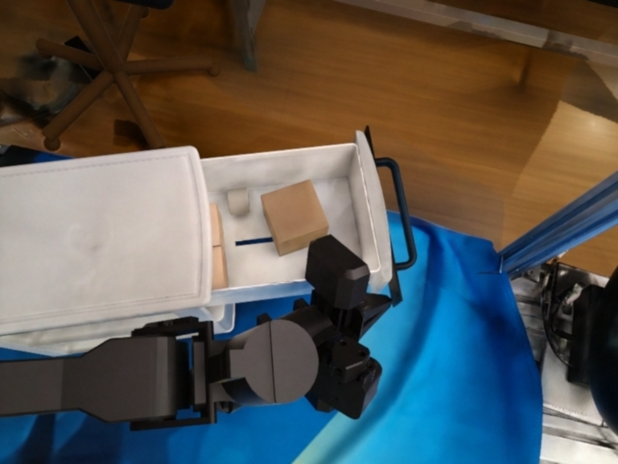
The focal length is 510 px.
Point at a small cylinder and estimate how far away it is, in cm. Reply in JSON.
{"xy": [236, 203], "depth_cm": 59.0}
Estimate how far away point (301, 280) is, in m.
0.51
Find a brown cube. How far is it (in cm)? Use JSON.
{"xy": [301, 223], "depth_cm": 55.2}
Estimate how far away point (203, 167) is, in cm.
56.0
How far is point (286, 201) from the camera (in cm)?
56.0
